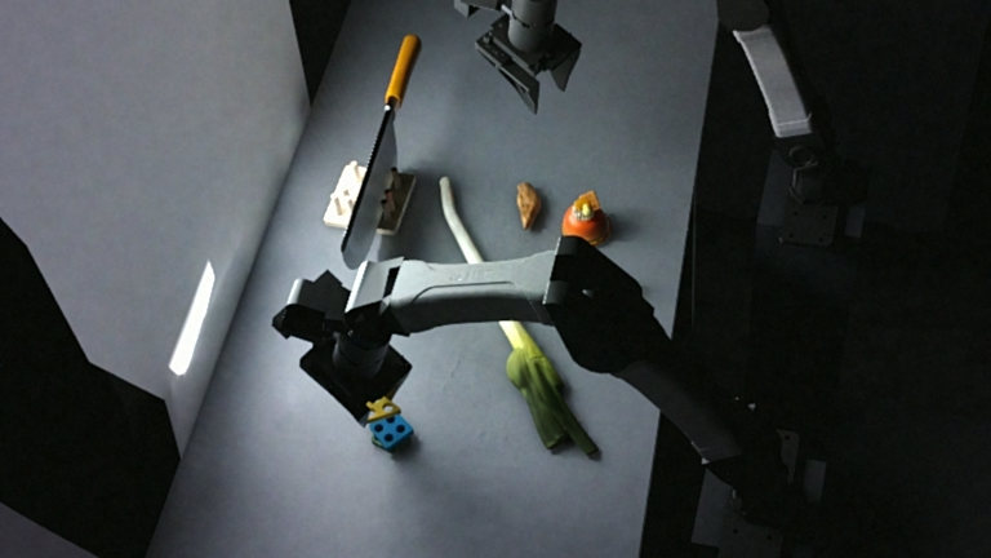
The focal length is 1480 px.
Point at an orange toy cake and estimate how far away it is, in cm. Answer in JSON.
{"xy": [592, 218], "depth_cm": 200.9}
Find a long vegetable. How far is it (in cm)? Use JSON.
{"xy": [528, 366], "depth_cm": 188.7}
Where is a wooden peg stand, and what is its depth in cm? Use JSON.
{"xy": [387, 218], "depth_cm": 207.6}
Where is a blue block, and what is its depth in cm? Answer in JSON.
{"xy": [396, 435], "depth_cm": 185.0}
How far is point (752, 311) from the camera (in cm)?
219.0
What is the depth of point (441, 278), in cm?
154.8
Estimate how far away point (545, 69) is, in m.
1.927
